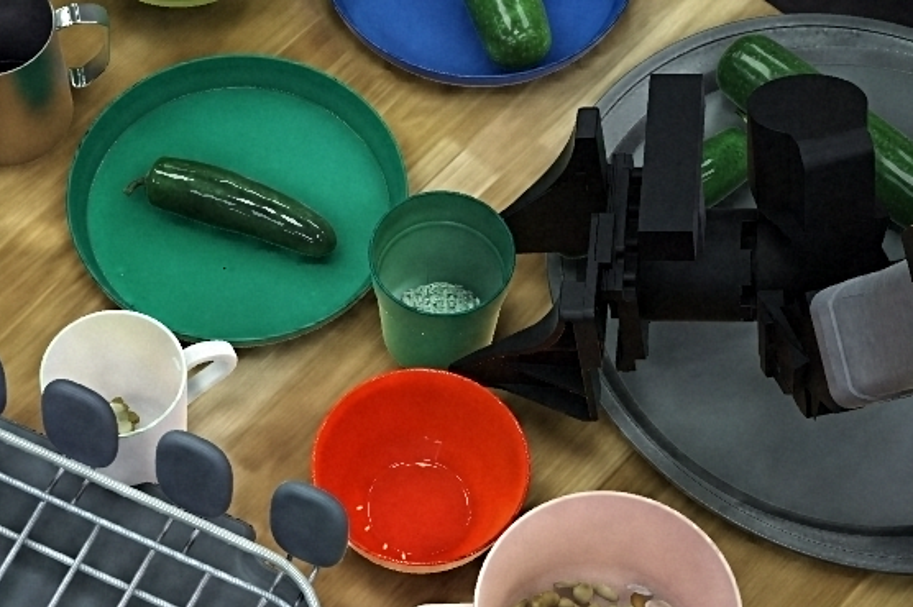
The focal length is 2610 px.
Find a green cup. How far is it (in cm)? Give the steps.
Location: (404, 237)
Edge pixels: (373, 281), (510, 281)
Size in the image = 510 - 373 = 137 px
Physical size ≈ 6.9 cm
Depth = focal length · physical size / size in the image = 2610 · 6.9 / 137 = 131.5 cm
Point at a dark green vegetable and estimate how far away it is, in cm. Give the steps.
Location: (184, 182)
Edge pixels: (147, 174), (336, 237)
Size in the image = √((336 - 147)² + (237 - 174)²) = 199 px
Physical size ≈ 10.8 cm
Depth = focal length · physical size / size in the image = 2610 · 10.8 / 199 = 141.6 cm
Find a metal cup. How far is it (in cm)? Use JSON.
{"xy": [23, 95], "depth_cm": 139.7}
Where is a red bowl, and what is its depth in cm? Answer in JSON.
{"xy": [411, 440], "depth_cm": 135.4}
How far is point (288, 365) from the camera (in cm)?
138.8
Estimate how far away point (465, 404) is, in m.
1.336
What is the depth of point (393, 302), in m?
1.316
